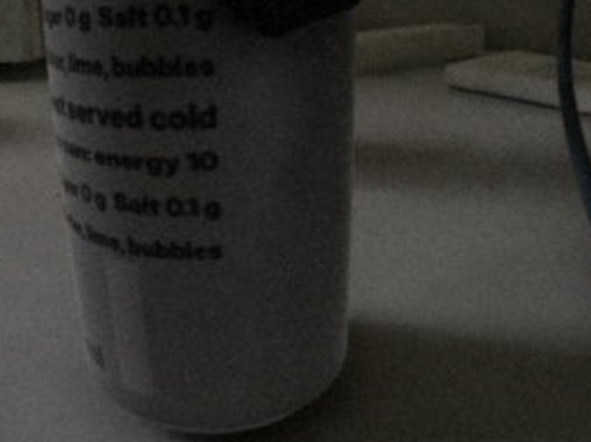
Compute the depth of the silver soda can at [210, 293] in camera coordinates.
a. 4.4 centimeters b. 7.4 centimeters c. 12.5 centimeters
c. 12.5 centimeters
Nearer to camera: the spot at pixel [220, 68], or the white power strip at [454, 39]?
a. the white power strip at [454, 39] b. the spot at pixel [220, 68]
b. the spot at pixel [220, 68]
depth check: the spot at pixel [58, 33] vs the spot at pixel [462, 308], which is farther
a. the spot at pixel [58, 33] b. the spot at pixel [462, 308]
b. the spot at pixel [462, 308]
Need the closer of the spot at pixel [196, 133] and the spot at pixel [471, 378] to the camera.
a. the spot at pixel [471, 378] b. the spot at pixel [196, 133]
b. the spot at pixel [196, 133]
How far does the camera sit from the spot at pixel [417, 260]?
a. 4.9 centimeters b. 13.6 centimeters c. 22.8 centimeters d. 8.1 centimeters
c. 22.8 centimeters
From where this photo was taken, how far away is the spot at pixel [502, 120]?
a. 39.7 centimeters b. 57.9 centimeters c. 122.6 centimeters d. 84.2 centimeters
a. 39.7 centimeters
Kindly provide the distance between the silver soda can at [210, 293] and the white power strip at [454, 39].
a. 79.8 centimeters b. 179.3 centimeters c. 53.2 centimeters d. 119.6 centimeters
c. 53.2 centimeters
